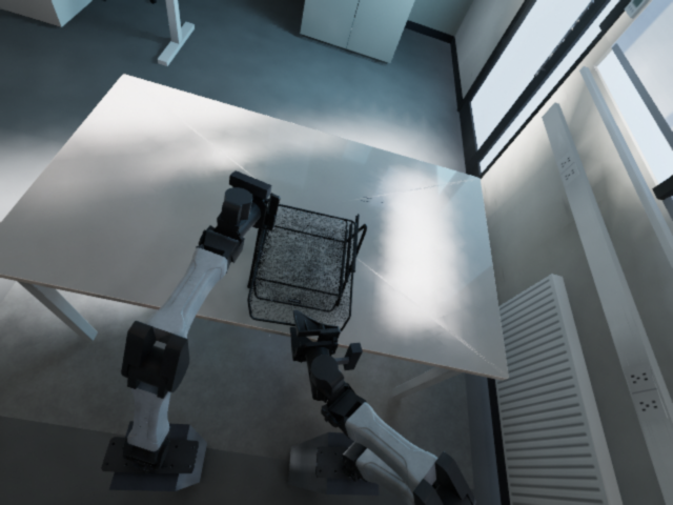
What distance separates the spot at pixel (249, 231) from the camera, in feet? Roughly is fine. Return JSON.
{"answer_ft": 4}
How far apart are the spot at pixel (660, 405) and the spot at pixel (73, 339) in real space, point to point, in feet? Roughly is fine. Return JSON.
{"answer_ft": 7}
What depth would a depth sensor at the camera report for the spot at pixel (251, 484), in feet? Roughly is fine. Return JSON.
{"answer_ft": 5}
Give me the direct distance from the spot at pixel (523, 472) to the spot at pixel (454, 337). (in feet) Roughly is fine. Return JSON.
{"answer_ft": 3}
